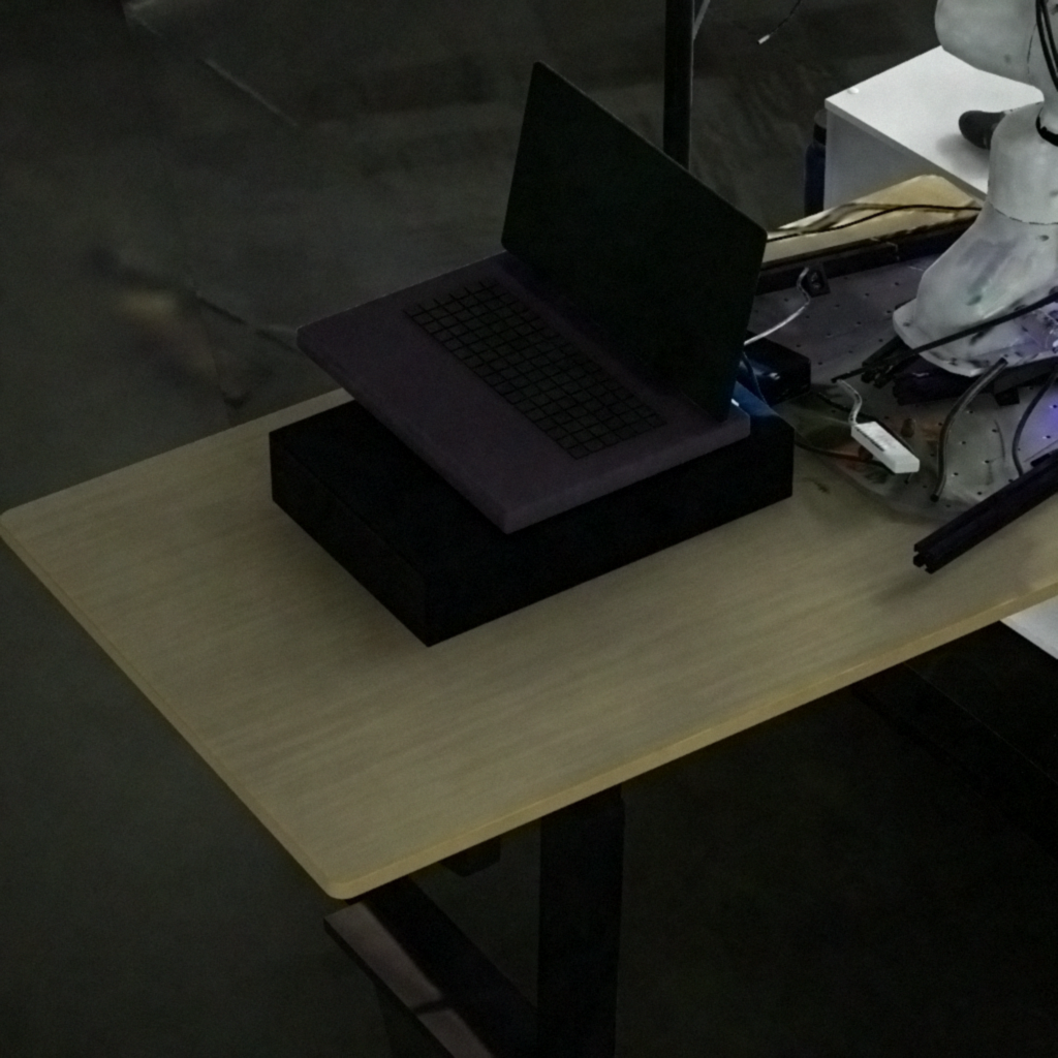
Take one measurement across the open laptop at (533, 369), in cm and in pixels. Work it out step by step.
Physical span ≈ 39.2 cm
Endpoints: (439, 475), (701, 181)
Span in the image = sqrt((701 - 439)^2 + (475 - 181)^2) = 394 px
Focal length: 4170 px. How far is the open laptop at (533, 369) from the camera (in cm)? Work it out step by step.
Distance from the camera = focal length * physical span / span in the image = 4170 * 39.2 / 394 = 414.9 cm
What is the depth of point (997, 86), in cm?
518.4
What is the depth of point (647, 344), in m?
4.263
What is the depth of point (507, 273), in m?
4.415
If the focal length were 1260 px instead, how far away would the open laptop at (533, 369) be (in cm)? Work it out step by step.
Distance from the camera = focal length * physical span / span in the image = 1260 * 39.2 / 394 = 125.4 cm
